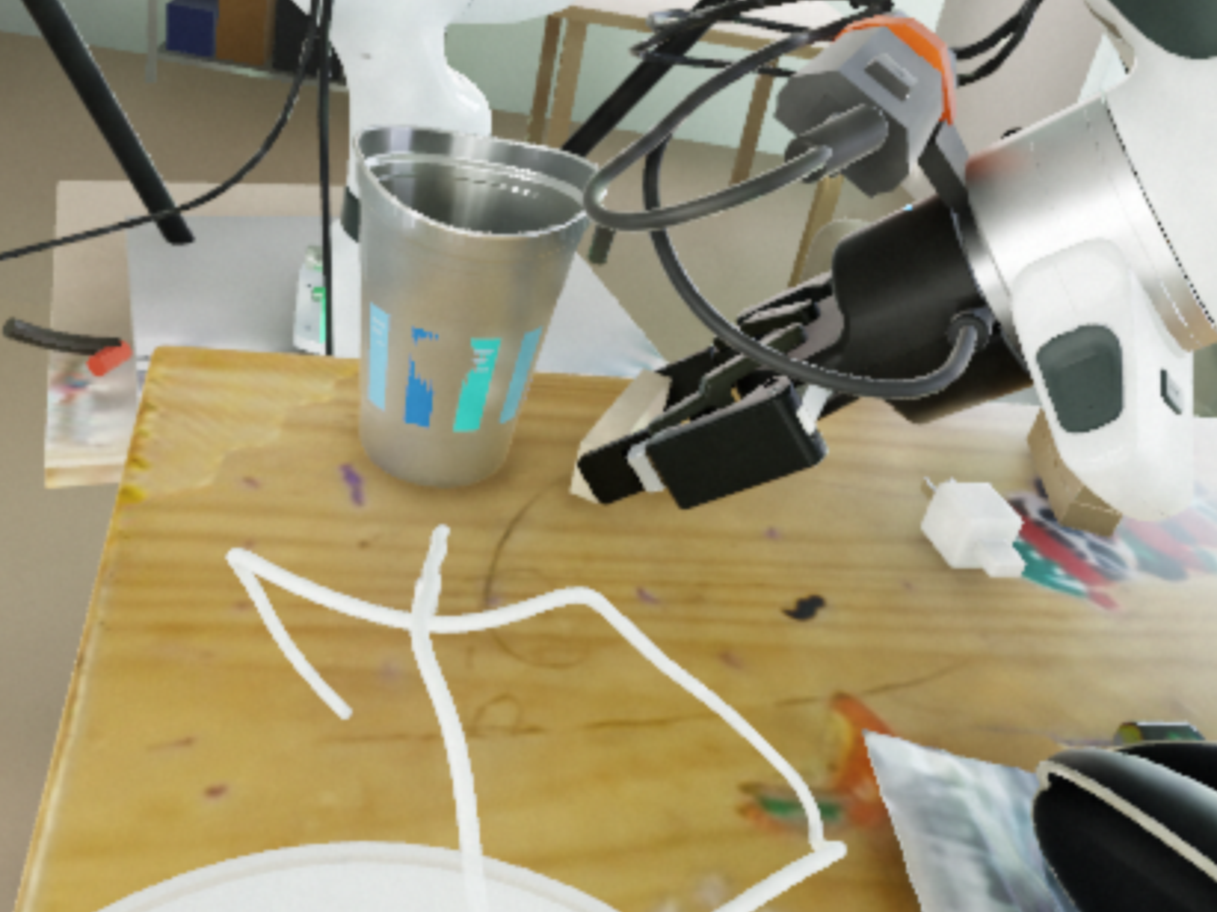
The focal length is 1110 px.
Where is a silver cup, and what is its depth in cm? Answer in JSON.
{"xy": [519, 220], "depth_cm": 45.6}
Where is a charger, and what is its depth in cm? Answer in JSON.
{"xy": [975, 537], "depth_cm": 45.1}
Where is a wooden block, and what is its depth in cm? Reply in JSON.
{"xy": [1037, 442], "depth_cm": 55.1}
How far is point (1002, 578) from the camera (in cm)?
46.1
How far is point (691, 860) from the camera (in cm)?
31.6
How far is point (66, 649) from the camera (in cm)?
160.0
